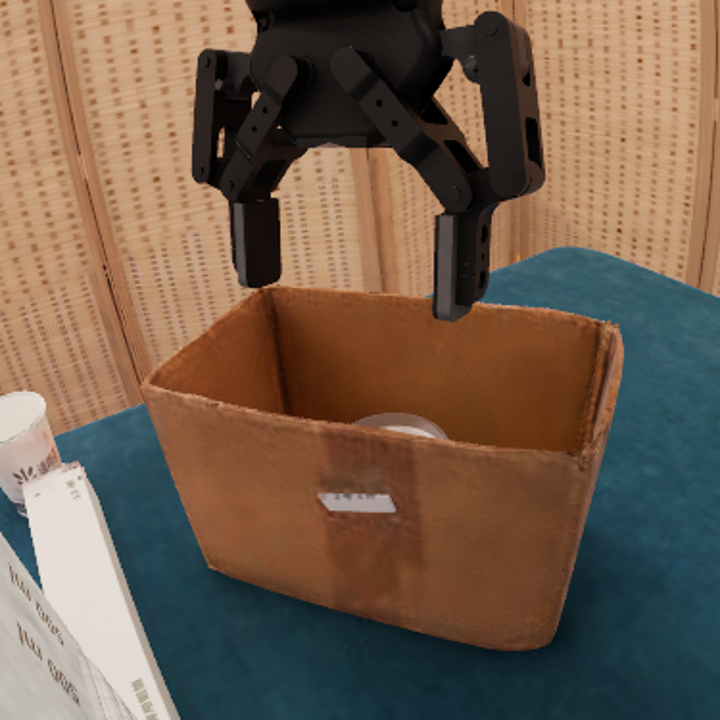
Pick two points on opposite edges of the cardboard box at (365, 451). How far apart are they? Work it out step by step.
Actual size ≈ 19.7 cm
Opposite edges: (332, 608), (399, 295)
Size in the image = √((399 - 332)² + (608 - 295)²) = 320 px
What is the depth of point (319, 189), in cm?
109.1
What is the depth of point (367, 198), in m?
1.117
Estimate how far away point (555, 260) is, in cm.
76.8
